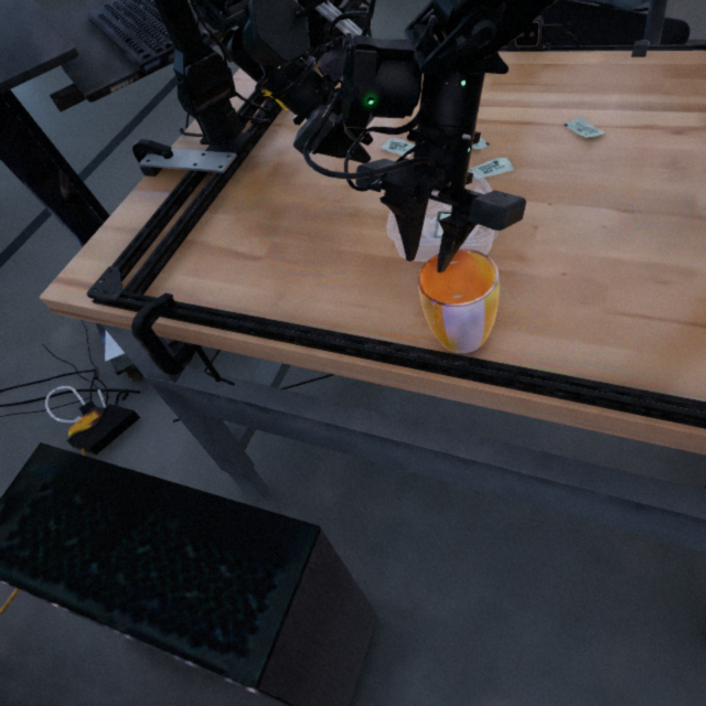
<question>Order the white sweetener packet @ 482,170 and the spot at pixel 78,372 by distance to the camera: which is closest?</question>
<answer>white sweetener packet @ 482,170</answer>
<question>Quick one: depth of the spot at pixel 54,431? (in meters) Number only.</question>
<answer>1.87</answer>
<question>Order the spot at pixel 364,440 and the spot at pixel 546,696 by distance to the camera: which is closest?</question>
<answer>spot at pixel 364,440</answer>
<question>Find the depth of the spot at pixel 340,547. (in meters) Number only.</question>
<answer>1.46</answer>
<question>please estimate depth for the spot at pixel 312,479
(in meters) Number only.</question>
<answer>1.59</answer>
